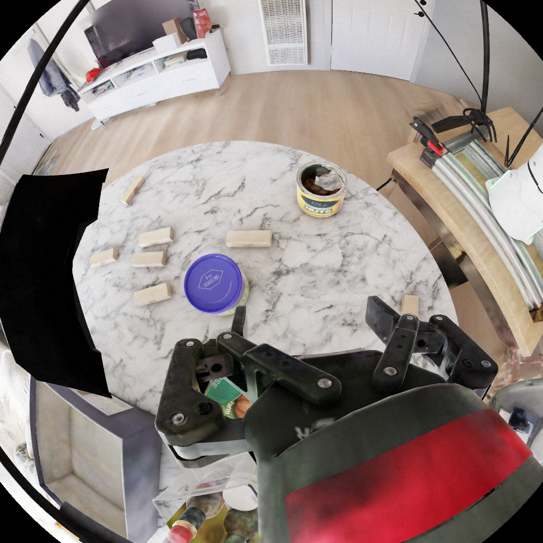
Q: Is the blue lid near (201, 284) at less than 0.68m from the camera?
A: Yes.
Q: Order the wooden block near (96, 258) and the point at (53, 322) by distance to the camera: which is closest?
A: point at (53, 322)
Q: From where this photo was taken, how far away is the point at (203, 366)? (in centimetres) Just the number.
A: 10.5
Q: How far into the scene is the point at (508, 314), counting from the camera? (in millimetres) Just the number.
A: 334
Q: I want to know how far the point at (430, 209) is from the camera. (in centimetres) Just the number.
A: 47.3
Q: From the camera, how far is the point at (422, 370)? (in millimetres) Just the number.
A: 79
